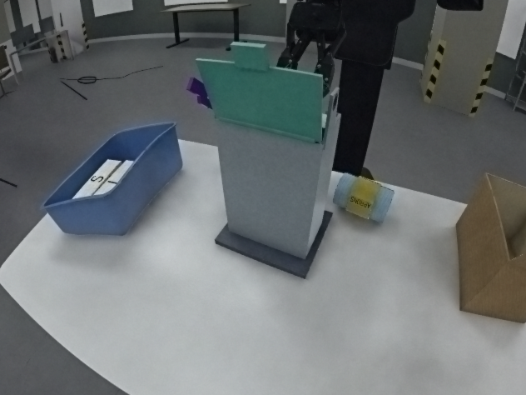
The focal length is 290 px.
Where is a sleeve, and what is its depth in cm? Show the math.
Location: (364, 192)
Edge pixels: (356, 214), (369, 179)
Apparent size = √((369 − 356)² + (214 − 179)²) = 37 px
True size ≈ 7.3 cm
Depth = focal length × true size ÷ apparent size = 290 × 7.3 ÷ 37 = 57.2 cm
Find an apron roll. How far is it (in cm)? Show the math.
Location: (380, 199)
Edge pixels: (375, 220), (388, 188)
Apparent size = √((388 − 375)² + (220 − 188)²) = 35 px
True size ≈ 6.7 cm
Depth = focal length × true size ÷ apparent size = 290 × 6.7 ÷ 35 = 55.5 cm
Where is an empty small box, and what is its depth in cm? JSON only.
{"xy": [114, 166], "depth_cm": 57.2}
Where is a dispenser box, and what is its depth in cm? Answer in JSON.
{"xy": [276, 222], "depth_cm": 44.8}
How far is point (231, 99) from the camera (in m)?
0.321
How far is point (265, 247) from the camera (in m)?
0.496
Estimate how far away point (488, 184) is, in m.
0.430
